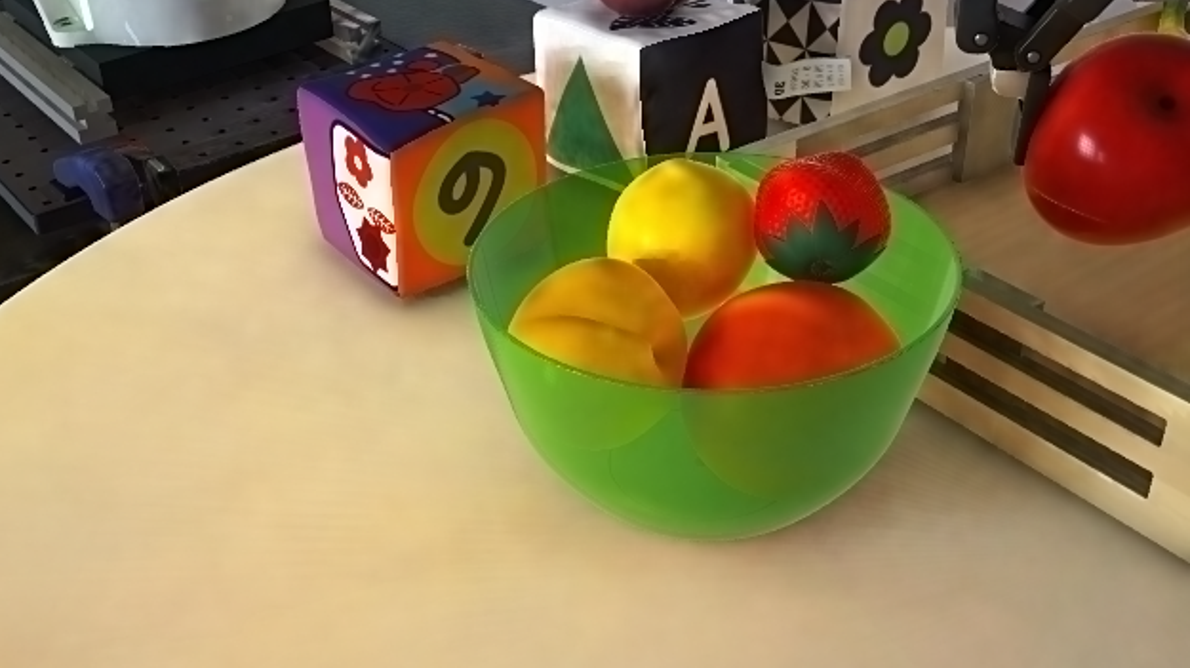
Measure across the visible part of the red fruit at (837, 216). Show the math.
Real size ≈ 4.4 cm
Edges: (754, 216), (891, 216)
Size in the image = 891 - 754 = 137 px
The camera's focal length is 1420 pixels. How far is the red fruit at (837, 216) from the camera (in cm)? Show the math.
Distance = focal length · real size / size in the image = 1420 · 4.4 / 137 = 45.6 cm
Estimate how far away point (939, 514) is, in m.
0.47
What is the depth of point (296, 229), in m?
0.67
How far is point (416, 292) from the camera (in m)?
0.61
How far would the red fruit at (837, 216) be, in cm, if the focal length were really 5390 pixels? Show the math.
Distance = focal length · real size / size in the image = 5390 · 4.4 / 137 = 173.1 cm
